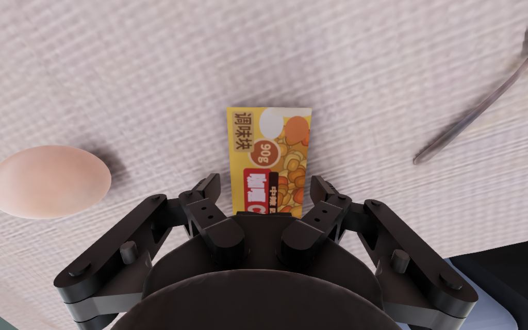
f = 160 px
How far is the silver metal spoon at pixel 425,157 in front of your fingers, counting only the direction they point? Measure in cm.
Estimated 0.9 cm.
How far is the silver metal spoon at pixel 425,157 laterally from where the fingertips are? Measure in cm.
15.5 cm to the right or so.
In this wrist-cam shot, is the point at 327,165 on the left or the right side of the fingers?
The point at 327,165? right.
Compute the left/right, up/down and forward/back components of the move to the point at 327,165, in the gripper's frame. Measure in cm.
The fingertips will meet the point at 327,165 after a gripper-frame move of 6.4 cm to the right, 1.2 cm up and 1.3 cm forward.
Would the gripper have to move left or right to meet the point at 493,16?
I'm going with right.
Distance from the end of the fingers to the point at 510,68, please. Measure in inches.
Looks like 8.9 in.
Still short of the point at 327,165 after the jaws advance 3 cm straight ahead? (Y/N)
N
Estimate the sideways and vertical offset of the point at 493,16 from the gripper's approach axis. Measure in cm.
It's 17.4 cm to the right and 13.4 cm up.
